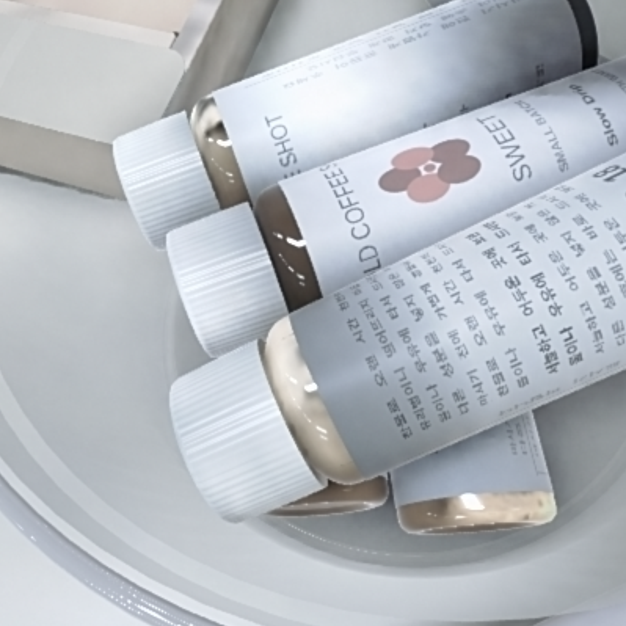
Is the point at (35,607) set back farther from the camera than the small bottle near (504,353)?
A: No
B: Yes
B
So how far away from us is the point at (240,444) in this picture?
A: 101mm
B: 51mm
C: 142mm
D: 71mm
D
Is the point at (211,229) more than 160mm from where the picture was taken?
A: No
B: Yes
A
